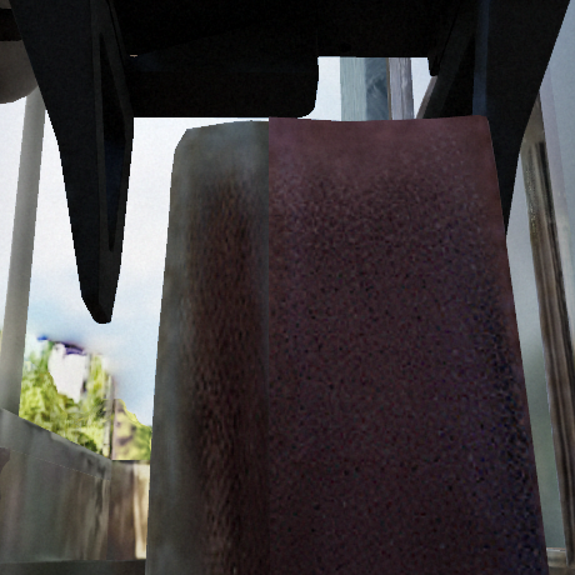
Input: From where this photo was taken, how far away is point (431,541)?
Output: 83 millimetres
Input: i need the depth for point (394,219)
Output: 97 millimetres
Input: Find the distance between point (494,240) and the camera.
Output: 95 millimetres
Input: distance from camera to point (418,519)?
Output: 84 millimetres
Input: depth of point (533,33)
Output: 150 millimetres
